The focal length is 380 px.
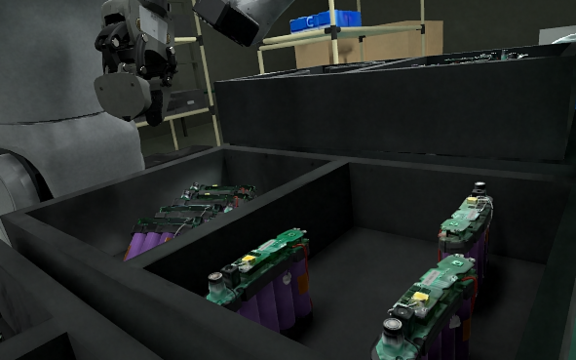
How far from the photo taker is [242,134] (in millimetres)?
722

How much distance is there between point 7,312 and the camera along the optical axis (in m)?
0.40

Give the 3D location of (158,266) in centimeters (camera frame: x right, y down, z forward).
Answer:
(-10.7, 7.1, 31.6)

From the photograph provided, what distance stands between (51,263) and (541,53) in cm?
81.5

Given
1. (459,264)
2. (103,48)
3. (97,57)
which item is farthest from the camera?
(97,57)

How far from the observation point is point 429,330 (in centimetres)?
22.3

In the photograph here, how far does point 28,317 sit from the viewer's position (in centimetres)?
32.2

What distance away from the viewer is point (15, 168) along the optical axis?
62.5cm

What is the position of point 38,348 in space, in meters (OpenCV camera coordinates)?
(-0.147, 0.100, 0.227)

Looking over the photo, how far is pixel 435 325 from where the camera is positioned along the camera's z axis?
0.23 m

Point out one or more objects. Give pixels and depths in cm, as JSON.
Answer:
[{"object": "black tray", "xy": [480, 124], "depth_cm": 46.4}]

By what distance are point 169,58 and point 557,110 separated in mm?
431

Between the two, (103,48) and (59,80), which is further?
(59,80)

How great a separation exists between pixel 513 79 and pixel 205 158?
1.541 ft

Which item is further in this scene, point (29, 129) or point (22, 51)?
point (29, 129)

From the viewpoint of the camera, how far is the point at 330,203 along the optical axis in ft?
1.65

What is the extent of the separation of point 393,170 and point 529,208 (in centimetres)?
15.5

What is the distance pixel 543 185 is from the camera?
0.39 metres
